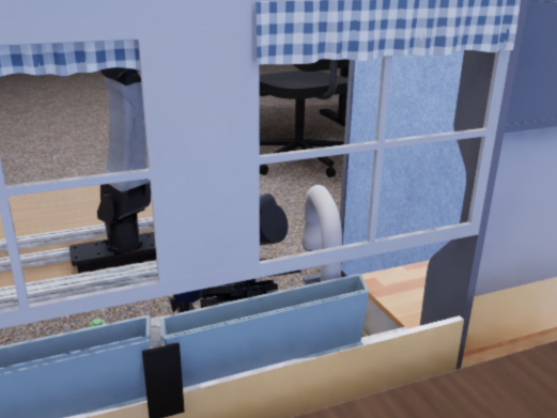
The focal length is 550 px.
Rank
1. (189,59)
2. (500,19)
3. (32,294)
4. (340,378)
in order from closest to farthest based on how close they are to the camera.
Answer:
(189,59)
(500,19)
(340,378)
(32,294)

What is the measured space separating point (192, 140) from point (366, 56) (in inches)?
7.01

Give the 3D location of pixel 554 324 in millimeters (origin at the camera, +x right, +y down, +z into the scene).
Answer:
(427, 179, 864)

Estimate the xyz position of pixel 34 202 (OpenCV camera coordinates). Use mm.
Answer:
(-584, -15, 1286)

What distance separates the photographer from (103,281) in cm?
93.4

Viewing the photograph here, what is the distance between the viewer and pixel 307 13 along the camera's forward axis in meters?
0.471

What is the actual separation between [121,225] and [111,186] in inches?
3.26

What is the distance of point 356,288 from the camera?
686 millimetres

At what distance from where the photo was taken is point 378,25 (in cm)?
50.6

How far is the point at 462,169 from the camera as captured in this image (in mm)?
1316

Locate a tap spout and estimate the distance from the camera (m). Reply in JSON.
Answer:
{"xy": [315, 230], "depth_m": 0.781}

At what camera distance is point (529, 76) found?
61.0 centimetres

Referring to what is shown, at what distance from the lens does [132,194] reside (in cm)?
96.2

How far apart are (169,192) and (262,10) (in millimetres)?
180

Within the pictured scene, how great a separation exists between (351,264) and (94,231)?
3.386 feet

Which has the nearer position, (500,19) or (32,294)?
(500,19)

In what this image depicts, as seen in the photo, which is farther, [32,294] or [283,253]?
[283,253]

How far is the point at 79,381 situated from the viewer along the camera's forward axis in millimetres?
539
